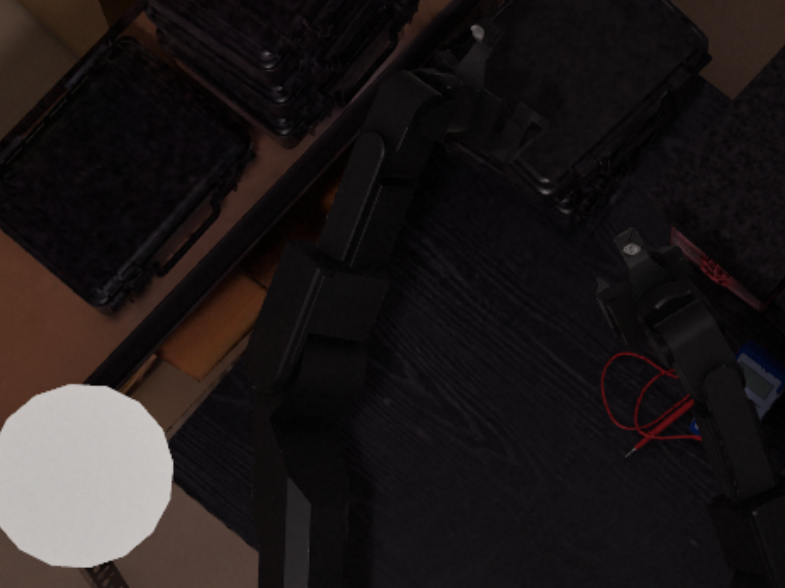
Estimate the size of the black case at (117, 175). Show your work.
True span ≈ 27.1 cm
Opposite edges: (39, 262), (196, 90)
Span in the image = √((196 - 39)² + (262 - 90)²) = 233 px
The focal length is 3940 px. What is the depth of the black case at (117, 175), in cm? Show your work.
Distance from the camera = focal length · true span / span in the image = 3940 · 27.1 / 233 = 458.3 cm
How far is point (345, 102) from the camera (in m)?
4.648
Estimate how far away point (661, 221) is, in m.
4.744
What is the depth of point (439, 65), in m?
4.391
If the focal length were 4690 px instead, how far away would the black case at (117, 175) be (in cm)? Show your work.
Distance from the camera = focal length · true span / span in the image = 4690 · 27.1 / 233 = 545.5 cm
